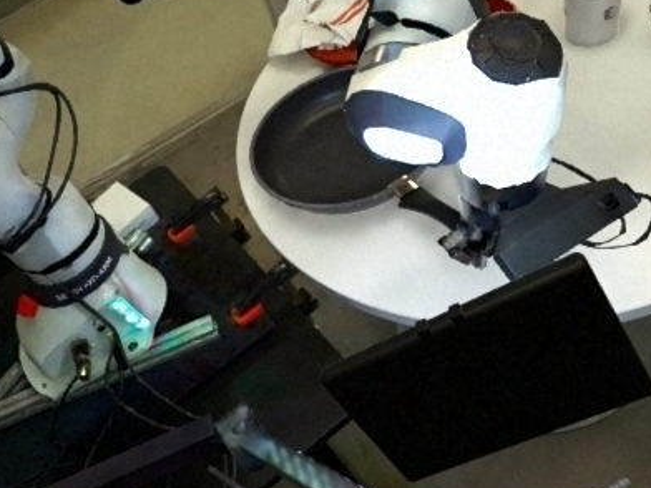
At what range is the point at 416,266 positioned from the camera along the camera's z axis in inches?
36.00

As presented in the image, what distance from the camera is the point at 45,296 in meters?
0.790

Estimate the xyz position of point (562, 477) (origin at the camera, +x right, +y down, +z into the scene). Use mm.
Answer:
(479, 480, 1404)

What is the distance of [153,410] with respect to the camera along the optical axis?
84.7 centimetres

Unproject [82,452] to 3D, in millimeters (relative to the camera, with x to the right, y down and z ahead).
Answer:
(-315, 267, 834)

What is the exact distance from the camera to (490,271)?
0.879m

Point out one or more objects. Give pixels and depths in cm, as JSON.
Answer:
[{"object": "white mug", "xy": [583, 5], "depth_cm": 102.9}]

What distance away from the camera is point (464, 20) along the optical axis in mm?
581

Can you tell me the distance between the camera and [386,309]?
2.904 feet

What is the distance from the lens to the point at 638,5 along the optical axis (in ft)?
3.649

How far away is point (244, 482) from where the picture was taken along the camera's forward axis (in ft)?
2.520
